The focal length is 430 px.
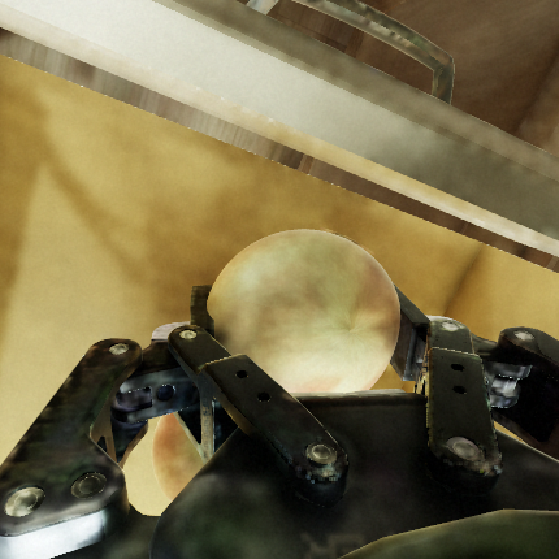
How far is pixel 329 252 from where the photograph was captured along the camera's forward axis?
13.6 cm

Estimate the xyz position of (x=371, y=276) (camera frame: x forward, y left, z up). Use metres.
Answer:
(0.138, -0.028, 0.001)

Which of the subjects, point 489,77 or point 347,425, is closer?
point 347,425

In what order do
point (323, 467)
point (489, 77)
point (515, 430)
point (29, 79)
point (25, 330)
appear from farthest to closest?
point (489, 77) > point (25, 330) > point (29, 79) > point (515, 430) > point (323, 467)

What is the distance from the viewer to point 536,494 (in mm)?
77

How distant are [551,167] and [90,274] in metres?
0.175

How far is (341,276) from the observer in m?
0.132

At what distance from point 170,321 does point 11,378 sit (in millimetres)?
85

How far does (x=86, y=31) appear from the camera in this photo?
0.075 meters

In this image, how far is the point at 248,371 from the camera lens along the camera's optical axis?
9.5cm

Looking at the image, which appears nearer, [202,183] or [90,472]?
[90,472]

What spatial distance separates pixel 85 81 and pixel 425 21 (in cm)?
61.0

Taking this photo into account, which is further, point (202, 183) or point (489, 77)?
point (489, 77)

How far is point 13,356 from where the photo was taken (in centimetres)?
19.7

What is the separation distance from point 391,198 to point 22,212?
0.377 m

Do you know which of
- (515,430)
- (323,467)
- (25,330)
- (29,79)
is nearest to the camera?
(323,467)

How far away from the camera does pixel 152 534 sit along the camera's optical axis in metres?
0.068

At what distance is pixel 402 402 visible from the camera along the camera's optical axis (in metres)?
0.099

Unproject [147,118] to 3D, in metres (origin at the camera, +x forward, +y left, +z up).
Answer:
(0.176, 0.055, 0.066)

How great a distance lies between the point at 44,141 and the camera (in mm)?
170

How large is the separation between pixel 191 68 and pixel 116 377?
2.72 inches

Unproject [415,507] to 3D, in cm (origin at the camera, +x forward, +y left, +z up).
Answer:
(7.2, -2.2, -3.8)

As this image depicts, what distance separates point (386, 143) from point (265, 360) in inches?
2.58
